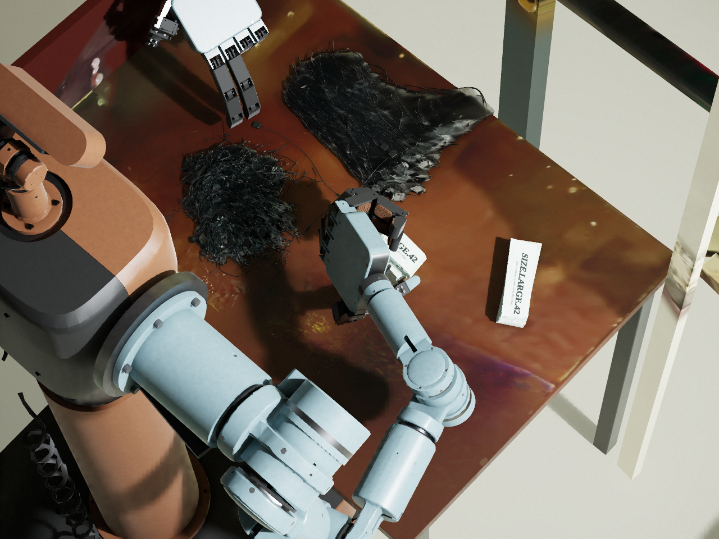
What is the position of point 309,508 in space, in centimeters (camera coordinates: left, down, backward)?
(5.7, 27.0, -220.3)

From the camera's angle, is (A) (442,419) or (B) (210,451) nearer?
(A) (442,419)

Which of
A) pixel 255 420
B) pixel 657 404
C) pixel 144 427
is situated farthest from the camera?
pixel 657 404

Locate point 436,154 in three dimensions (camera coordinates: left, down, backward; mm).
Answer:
(-110, -164, -2796)

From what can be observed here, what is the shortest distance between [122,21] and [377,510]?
2.805 ft

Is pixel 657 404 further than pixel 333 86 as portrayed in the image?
Yes

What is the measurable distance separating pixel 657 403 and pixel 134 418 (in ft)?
2.90

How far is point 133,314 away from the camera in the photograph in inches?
83.76

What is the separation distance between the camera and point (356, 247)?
2.52 m

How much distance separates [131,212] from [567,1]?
3.257 feet

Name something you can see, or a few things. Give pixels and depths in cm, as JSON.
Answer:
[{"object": "dark grey metal rack", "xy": [655, 52], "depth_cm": 285.1}]

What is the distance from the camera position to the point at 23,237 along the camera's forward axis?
215.8cm

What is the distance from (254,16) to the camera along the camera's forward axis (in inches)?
106.55

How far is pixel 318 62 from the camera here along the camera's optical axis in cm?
286.1

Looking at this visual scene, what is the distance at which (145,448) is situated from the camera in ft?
8.85

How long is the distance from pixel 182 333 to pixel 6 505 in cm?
104.4

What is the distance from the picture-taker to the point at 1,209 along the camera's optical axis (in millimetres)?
2166

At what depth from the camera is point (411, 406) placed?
96.60 inches
